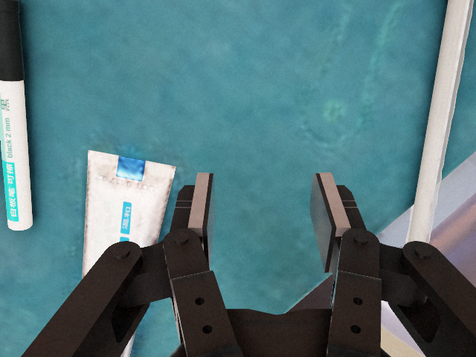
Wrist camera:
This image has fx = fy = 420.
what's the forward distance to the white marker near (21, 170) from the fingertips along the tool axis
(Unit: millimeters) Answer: 84
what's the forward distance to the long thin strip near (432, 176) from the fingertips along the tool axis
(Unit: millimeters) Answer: 79
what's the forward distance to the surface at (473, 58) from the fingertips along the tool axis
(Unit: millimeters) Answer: 104
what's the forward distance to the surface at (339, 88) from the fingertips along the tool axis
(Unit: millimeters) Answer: 102
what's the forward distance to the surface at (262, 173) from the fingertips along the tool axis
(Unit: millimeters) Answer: 92
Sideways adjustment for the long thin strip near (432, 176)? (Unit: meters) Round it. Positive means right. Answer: +0.11
